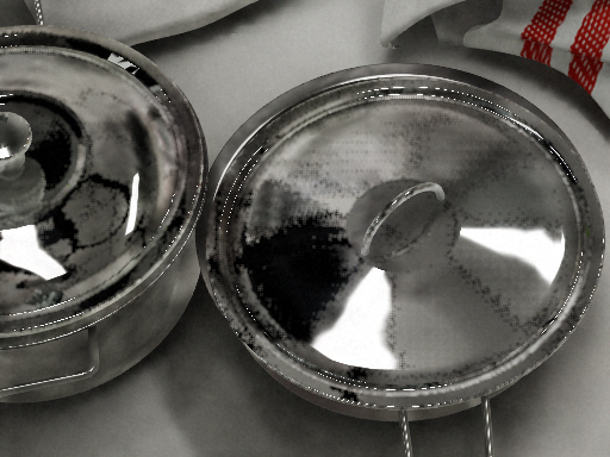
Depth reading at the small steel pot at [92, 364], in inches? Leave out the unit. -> 16.9
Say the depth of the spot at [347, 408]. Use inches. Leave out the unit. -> 17.7
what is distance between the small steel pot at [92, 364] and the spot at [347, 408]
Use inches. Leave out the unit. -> 2.6
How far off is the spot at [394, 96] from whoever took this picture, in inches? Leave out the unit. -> 18.8
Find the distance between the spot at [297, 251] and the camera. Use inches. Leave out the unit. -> 17.7
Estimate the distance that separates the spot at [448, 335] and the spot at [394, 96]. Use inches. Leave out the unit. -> 2.9
